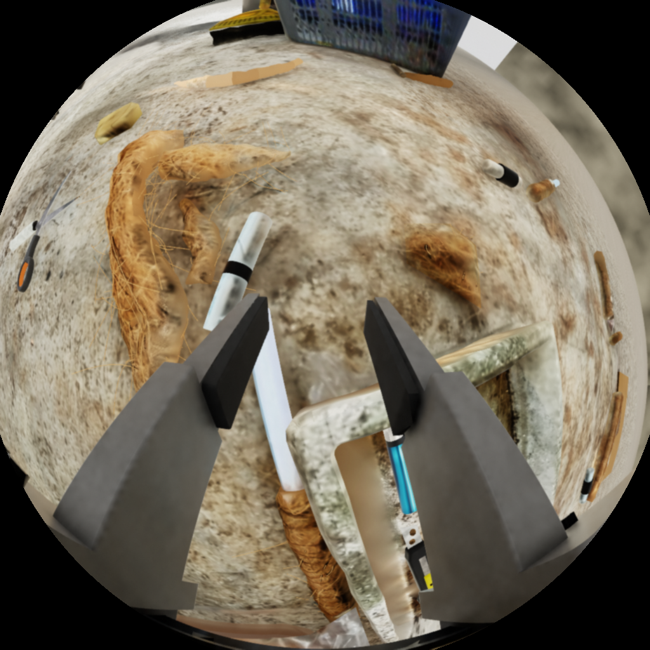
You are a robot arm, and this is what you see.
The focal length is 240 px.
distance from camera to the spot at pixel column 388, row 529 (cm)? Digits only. 13.0
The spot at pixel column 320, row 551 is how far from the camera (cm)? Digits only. 11.0
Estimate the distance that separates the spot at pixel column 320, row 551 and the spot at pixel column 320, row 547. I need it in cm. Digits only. 0.3
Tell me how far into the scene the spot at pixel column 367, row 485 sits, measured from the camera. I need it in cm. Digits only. 13.4
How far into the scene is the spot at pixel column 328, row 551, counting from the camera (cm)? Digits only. 11.2
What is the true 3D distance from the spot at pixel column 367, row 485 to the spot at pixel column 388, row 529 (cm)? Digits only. 5.3
